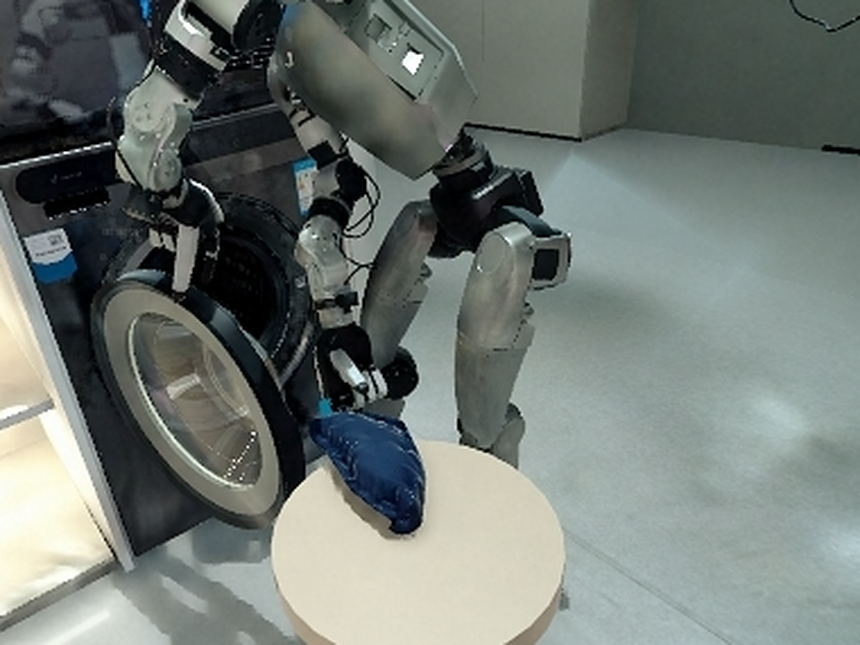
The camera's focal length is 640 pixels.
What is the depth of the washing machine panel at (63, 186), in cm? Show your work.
Physical size: about 10.1 cm
Opposite edges: (56, 158), (73, 221)
Size in the image = sqrt((73 - 56)^2 + (221 - 158)^2) = 65 px
Depth = focal length * physical size / size in the image = 640 * 10.1 / 65 = 99.4 cm
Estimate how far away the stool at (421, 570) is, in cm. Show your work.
Physical size: about 31.6 cm
Opposite edges: (274, 570), (563, 570)
Size in the image = 563 - 274 = 289 px
Depth = focal length * physical size / size in the image = 640 * 31.6 / 289 = 70.0 cm
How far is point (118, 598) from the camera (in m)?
1.282
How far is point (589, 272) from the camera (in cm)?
237.5
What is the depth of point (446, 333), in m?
2.082
